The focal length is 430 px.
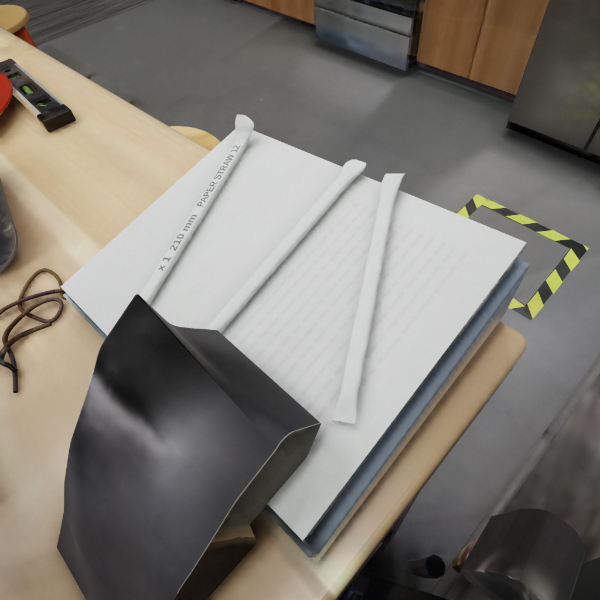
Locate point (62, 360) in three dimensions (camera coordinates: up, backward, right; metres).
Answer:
(-0.049, -0.342, -0.190)

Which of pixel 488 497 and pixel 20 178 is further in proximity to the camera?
pixel 488 497

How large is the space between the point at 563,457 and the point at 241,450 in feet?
4.364

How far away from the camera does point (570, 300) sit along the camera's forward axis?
4.956 ft

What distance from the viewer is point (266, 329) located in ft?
0.918

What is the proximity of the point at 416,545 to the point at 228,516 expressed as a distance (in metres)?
1.085

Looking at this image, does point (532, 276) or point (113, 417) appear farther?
point (532, 276)

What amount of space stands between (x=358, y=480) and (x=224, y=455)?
89mm

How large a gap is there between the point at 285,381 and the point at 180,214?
0.183 metres

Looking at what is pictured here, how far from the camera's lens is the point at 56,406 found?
1.042ft

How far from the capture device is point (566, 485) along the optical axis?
3.808 feet

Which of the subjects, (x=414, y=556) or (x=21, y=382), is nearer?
(x=21, y=382)

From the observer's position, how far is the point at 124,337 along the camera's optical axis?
19.4 centimetres

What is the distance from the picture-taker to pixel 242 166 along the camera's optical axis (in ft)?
1.217

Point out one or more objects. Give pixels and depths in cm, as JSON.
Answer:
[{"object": "wrapped straw", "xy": [230, 311], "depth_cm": 28.5}, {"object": "black holder", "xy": [174, 464], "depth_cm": 18.8}, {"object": "spirit level", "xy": [33, 95], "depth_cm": 58.5}, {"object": "dark cable", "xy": [3, 351], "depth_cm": 34.2}]

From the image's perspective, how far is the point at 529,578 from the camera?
410mm

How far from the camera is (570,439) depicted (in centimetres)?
123.1

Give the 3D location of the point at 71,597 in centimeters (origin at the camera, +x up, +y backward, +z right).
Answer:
(-17.1, -24.4, -13.1)
